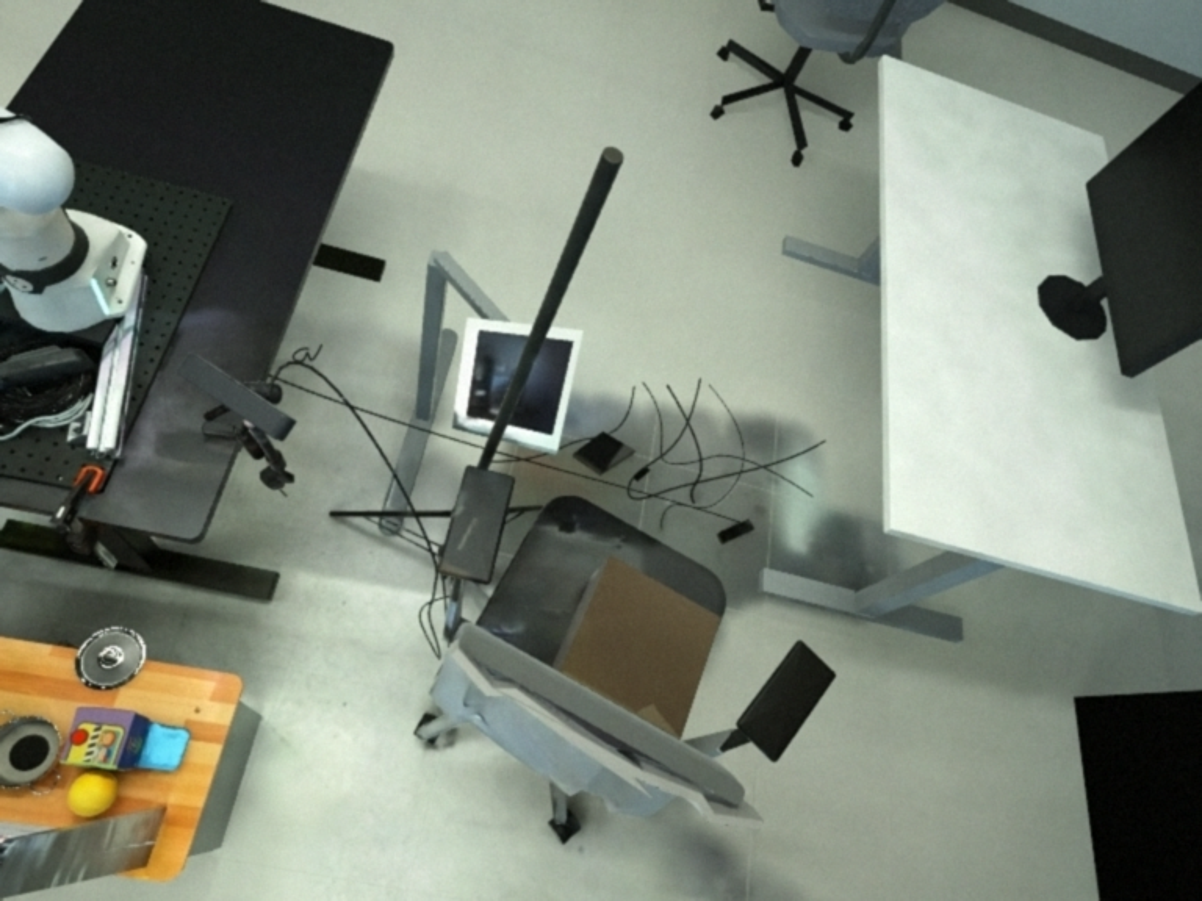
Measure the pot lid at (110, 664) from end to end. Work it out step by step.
True size ≈ 9.8 cm
Edges: (110, 627), (110, 689)
Size in the image = 689 - 627 = 62 px
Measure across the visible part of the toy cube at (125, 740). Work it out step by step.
True size ≈ 8.6 cm
Edges: (122, 771), (128, 710)
Size in the image = √((128 - 122)² + (771 - 710)²) = 61 px
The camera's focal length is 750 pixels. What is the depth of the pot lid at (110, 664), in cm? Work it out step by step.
Distance from the camera = focal length × true size / size in the image = 750 × 9.8 / 62 = 118.5 cm
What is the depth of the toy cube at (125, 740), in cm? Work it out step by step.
Distance from the camera = focal length × true size / size in the image = 750 × 8.6 / 61 = 105.7 cm
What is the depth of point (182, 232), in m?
1.377
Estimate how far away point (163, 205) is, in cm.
138.9
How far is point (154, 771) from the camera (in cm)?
115.3
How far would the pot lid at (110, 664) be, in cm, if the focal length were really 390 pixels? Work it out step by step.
Distance from the camera = focal length × true size / size in the image = 390 × 9.8 / 62 = 61.6 cm
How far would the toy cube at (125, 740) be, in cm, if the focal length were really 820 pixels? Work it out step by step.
Distance from the camera = focal length × true size / size in the image = 820 × 8.6 / 61 = 115.6 cm
